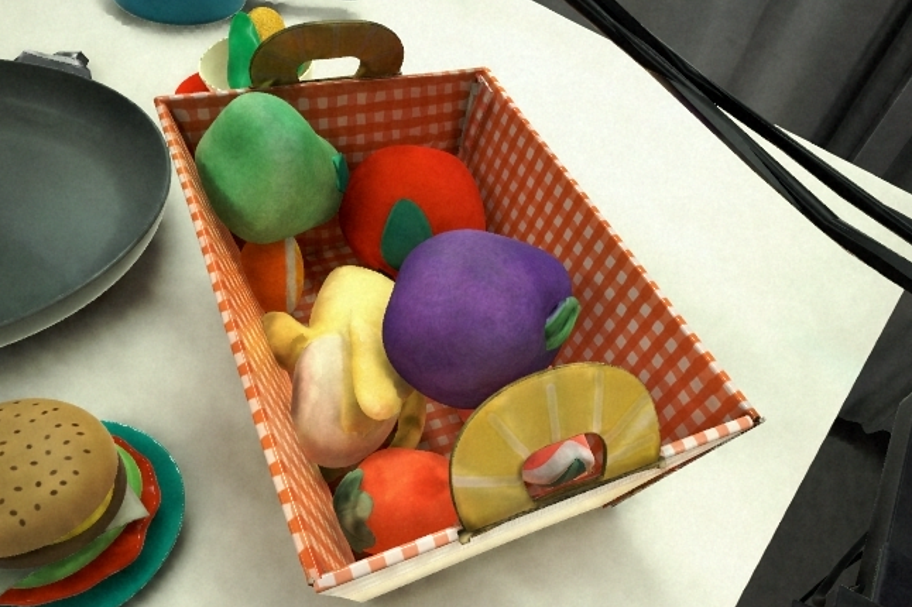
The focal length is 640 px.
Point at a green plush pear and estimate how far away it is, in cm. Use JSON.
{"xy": [297, 178], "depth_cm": 29.4}
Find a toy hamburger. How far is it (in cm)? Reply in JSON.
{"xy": [13, 515], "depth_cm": 22.0}
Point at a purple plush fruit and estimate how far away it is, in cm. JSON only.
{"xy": [477, 322], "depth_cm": 23.3}
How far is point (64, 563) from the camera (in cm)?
24.5
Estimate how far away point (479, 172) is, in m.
0.384
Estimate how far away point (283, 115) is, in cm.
28.8
